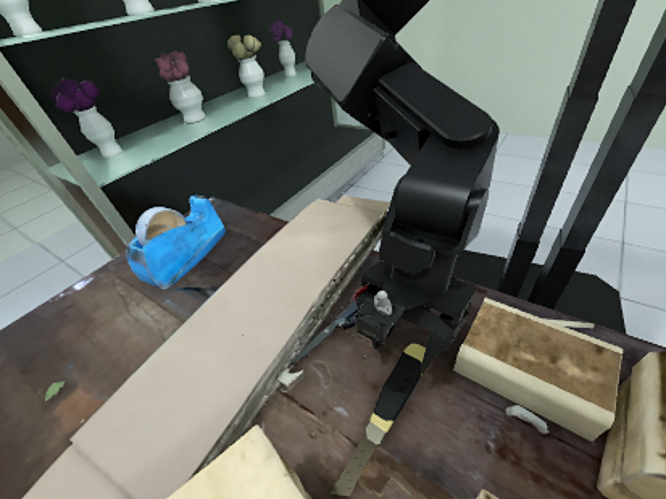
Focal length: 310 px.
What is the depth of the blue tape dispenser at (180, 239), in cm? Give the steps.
True size ≈ 19.1 cm
Edge pixels: (137, 275), (215, 212)
Size in the image = √((215 − 137)² + (275 − 212)²) = 100 px
Depth = focal length × true size ÷ size in the image = 310 × 19.1 ÷ 100 = 59.2 cm
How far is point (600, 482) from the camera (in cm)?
28.5
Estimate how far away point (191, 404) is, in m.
0.368
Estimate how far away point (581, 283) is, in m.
1.087
